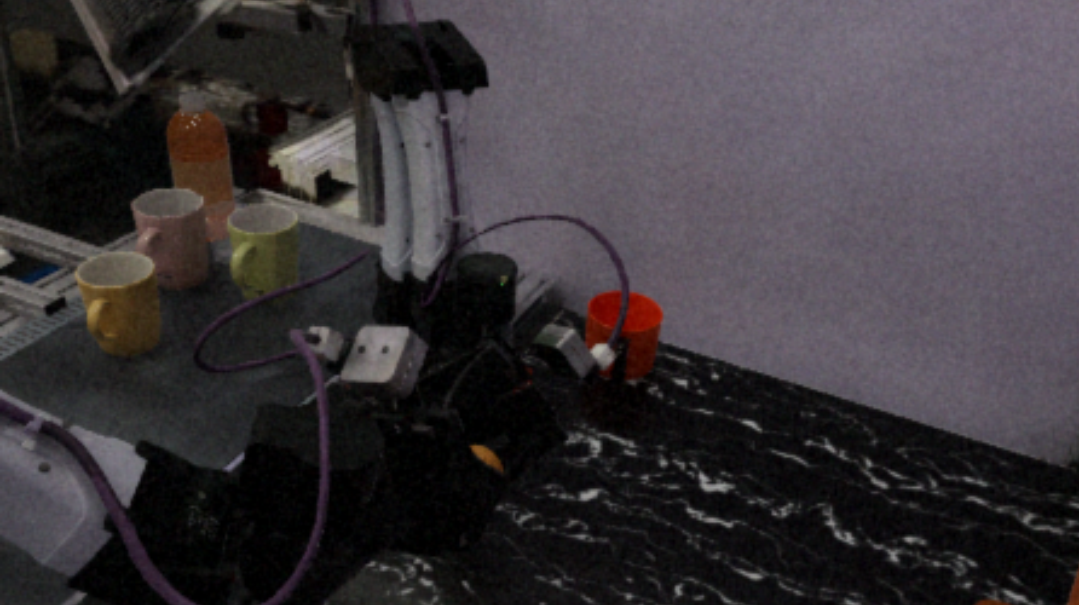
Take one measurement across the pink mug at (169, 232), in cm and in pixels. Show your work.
Actual size ~ 13.2 cm
Endpoints: (167, 189), (173, 290)
Size in the image = sqrt((173 - 167)**2 + (290 - 189)**2) = 101 px
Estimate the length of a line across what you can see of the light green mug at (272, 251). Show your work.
Actual size ~ 8.1 cm
Endpoints: (232, 251), (297, 251)
Size in the image = 297 - 232 = 65 px
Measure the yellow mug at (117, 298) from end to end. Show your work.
Actual size ~ 12.2 cm
Endpoints: (113, 252), (123, 355)
Size in the image = sqrt((123 - 113)**2 + (355 - 252)**2) = 103 px
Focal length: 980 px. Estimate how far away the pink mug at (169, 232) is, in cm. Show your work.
Distance from the camera = focal length * actual size / size in the image = 980 * 13.2 / 101 = 128.1 cm
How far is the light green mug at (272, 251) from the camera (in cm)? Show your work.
Distance from the camera = focal length * actual size / size in the image = 980 * 8.1 / 65 = 122.1 cm
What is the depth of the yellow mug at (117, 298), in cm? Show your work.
Distance from the camera = focal length * actual size / size in the image = 980 * 12.2 / 103 = 116.1 cm
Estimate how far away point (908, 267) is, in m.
1.208
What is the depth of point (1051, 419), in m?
1.236
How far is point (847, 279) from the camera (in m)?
1.247
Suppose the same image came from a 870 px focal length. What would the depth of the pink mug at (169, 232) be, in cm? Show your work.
Distance from the camera = focal length * actual size / size in the image = 870 * 13.2 / 101 = 113.7 cm
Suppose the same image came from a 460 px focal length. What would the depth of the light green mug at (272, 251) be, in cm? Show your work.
Distance from the camera = focal length * actual size / size in the image = 460 * 8.1 / 65 = 57.3 cm
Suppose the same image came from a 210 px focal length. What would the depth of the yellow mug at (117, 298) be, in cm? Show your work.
Distance from the camera = focal length * actual size / size in the image = 210 * 12.2 / 103 = 24.9 cm
